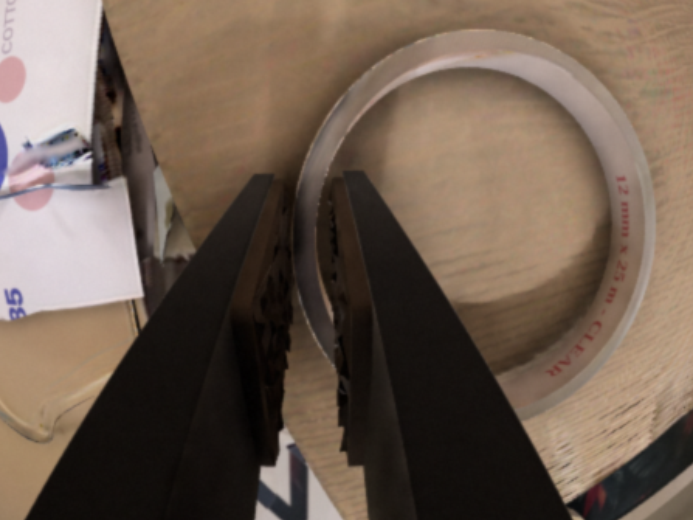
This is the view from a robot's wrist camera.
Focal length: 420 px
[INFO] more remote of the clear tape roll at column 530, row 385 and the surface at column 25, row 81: The surface at column 25, row 81.
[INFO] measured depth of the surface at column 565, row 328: 3.9 inches.
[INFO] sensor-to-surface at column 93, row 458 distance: 0.8 inches.
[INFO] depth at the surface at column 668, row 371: 4.3 inches.
